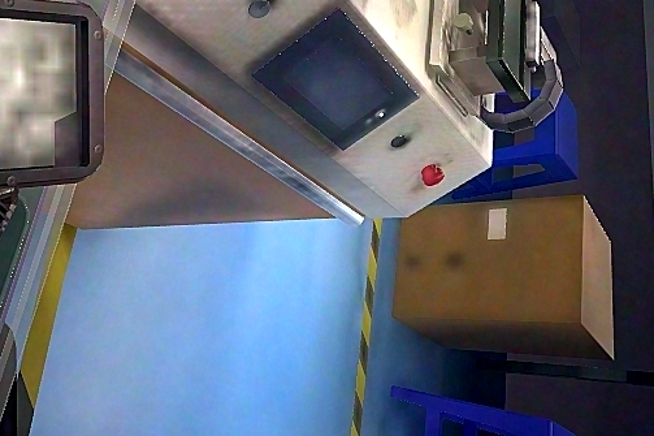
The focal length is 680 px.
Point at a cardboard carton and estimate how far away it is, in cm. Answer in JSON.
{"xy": [479, 284], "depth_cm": 197.1}
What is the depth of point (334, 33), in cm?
57.3
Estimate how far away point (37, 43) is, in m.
0.193
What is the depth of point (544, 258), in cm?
189.8
